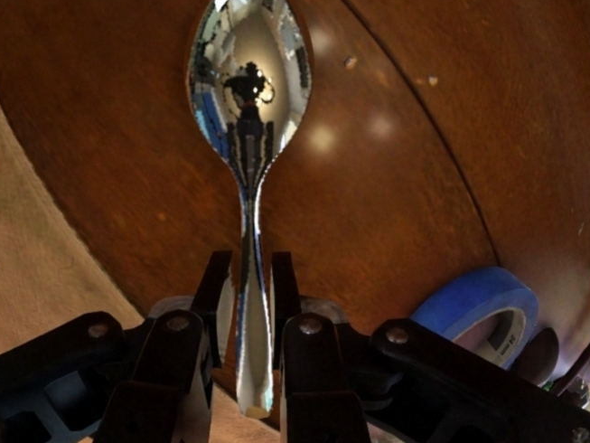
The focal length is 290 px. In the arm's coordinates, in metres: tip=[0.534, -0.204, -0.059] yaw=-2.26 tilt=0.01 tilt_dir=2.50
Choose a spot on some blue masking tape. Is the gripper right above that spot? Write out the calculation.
Blue masking tape: at (459, 298)
Going straight down, the gripper lands at: (254, 239)
Offset right in the picture: about 0.109 m
Offset up in the picture: about -0.033 m
Picture right, in the arm's axes = (cos(yaw), sin(yaw)) = (cos(-2.26), sin(-2.26)) = (-0.636, -0.772)
Picture up, in the arm's axes = (-sin(yaw), cos(yaw)) = (0.772, -0.636)
Move = offset right * picture right + offset up * picture up = 0.109 * (-0.636, -0.772) + (-0.033) * (0.772, -0.636) = (-0.095, -0.063) m
Target = tip + move = (0.534, -0.204) + (-0.095, -0.063) = (0.439, -0.267) m
Distance to move = sqrt((-0.095)^2 + (-0.063)^2) = 0.114 m
Lined up (within 0.02 m)? 0.114 >= 0.02, so no
